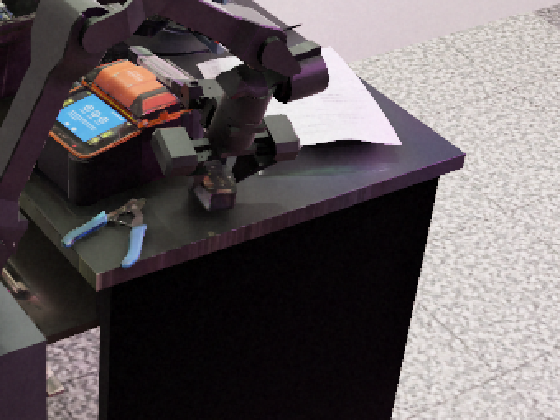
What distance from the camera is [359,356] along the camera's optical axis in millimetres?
2042

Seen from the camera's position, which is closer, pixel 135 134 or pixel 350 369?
pixel 135 134

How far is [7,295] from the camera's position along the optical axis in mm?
1546

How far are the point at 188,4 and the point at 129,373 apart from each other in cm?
54.1

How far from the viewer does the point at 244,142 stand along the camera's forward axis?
5.349 ft

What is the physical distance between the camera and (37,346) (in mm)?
1486

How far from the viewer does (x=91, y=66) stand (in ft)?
4.526

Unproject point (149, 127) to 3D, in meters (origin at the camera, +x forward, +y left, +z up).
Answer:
(1.709, 0.168, 0.106)

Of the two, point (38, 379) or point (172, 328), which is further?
point (172, 328)

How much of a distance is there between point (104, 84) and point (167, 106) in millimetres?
93

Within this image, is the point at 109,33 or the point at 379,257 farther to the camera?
the point at 379,257

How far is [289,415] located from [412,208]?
37.1cm

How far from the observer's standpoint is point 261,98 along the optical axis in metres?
1.569

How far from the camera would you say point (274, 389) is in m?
1.955

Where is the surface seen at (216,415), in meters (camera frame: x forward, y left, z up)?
(1.905, 0.091, -0.295)

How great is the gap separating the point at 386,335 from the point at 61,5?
2.924 feet

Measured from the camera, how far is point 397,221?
1919 mm

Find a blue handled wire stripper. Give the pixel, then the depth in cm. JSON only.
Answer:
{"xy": [137, 231], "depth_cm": 165.7}
